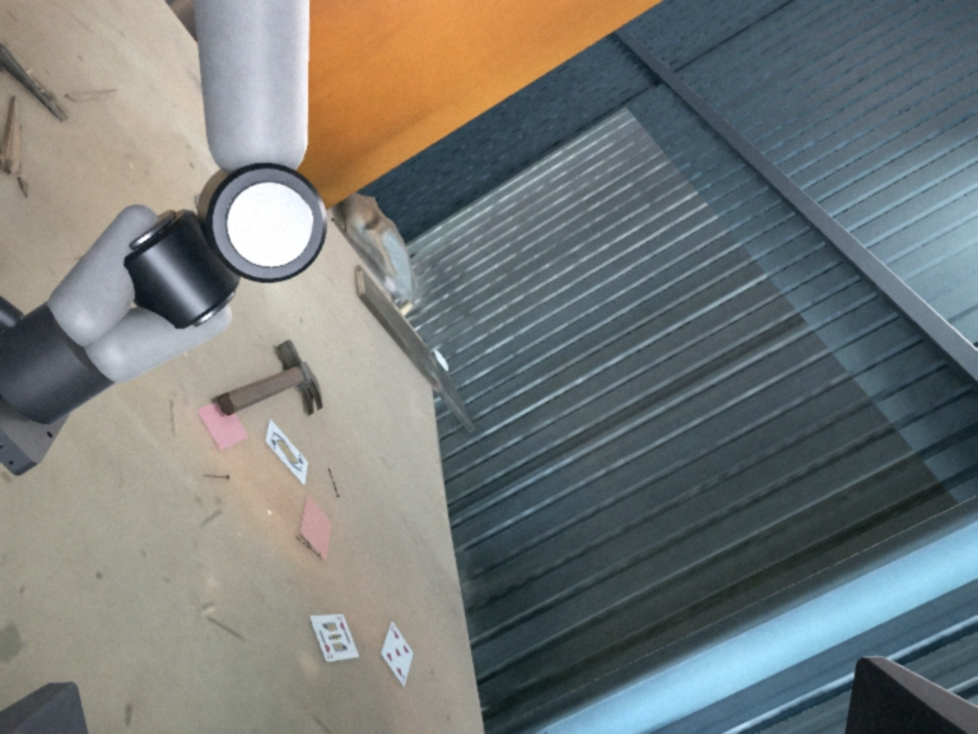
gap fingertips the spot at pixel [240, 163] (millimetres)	436
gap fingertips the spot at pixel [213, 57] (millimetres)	446
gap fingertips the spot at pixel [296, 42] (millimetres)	447
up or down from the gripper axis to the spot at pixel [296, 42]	up
